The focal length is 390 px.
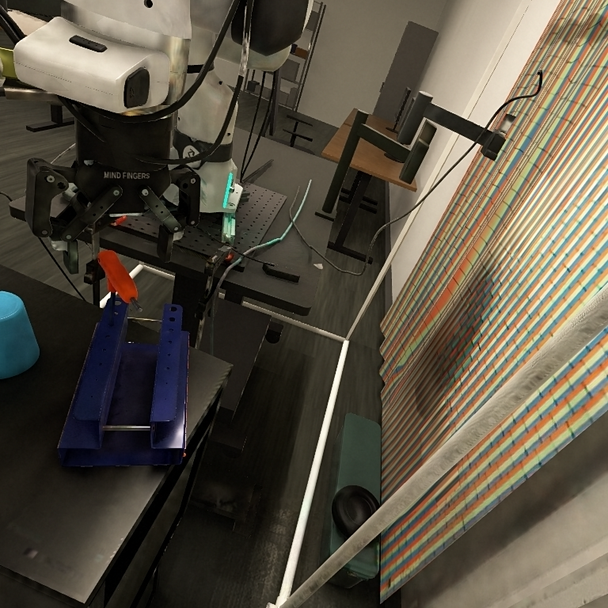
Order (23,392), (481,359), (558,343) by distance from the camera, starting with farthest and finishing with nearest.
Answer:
(481,359) > (558,343) > (23,392)

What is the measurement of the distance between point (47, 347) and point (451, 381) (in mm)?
1070

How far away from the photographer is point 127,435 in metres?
0.45

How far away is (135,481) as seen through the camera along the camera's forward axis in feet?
1.35

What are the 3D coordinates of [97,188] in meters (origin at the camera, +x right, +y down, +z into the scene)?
(-0.177, -0.100, 0.332)

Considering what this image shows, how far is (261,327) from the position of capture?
68.39 inches

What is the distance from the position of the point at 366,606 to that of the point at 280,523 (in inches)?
14.69

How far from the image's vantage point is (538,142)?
120.1 centimetres

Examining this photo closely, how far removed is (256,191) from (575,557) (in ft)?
3.52

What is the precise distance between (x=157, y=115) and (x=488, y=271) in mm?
1167

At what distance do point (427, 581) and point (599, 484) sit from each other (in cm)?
64.0

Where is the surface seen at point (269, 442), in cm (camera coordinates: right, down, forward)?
(-14.5, 58.4, 163.1)

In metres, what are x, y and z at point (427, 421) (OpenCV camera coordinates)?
(0.403, 0.385, 1.265)

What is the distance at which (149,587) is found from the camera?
1014mm

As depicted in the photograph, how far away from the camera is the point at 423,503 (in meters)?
1.10

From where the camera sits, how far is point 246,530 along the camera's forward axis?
1.30m

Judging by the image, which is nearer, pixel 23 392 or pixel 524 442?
pixel 23 392

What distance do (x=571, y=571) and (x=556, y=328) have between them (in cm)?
45.4

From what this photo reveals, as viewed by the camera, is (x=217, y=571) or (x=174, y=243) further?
(x=217, y=571)

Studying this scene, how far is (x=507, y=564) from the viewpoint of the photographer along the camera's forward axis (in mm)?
843

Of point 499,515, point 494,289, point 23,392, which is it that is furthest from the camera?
point 494,289

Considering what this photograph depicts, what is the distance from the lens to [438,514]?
3.302ft
